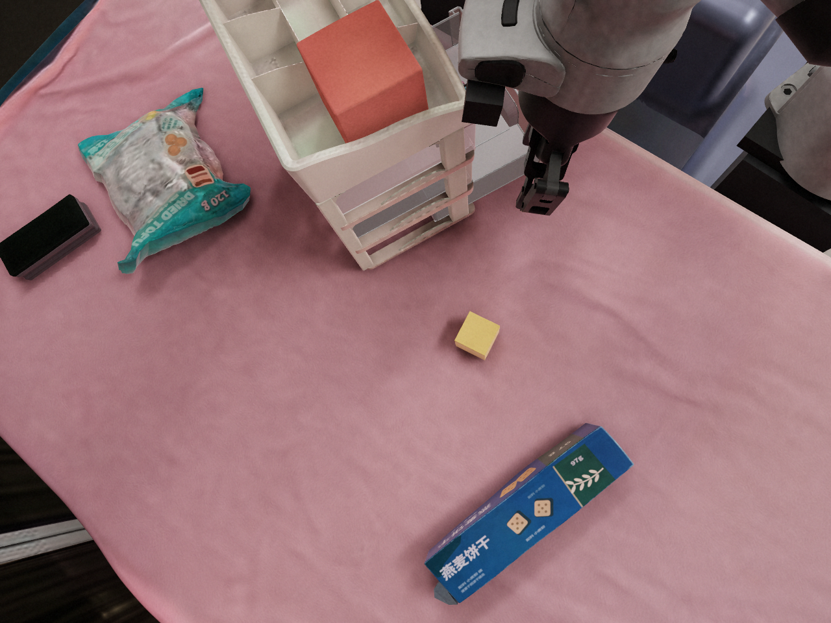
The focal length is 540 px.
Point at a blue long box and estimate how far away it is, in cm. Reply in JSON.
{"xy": [498, 541], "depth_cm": 49.8}
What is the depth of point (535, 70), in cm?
33.3
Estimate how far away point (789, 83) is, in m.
0.594
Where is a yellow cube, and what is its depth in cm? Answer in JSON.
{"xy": [474, 341], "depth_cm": 55.7}
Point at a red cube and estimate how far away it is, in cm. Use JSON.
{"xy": [365, 76], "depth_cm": 37.9}
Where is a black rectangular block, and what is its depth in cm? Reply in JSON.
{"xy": [56, 228], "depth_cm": 65.5}
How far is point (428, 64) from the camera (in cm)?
45.5
